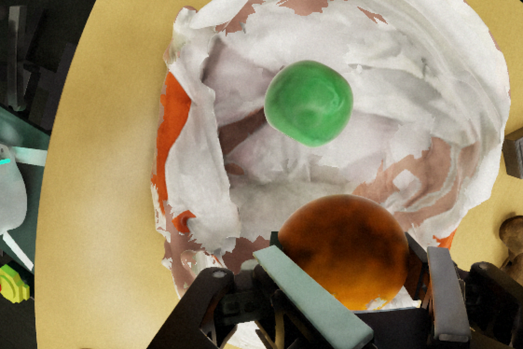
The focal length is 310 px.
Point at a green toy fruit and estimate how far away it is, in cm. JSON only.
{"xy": [309, 90], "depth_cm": 22.2}
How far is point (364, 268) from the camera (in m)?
0.125
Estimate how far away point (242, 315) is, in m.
0.114
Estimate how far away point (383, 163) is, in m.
0.314
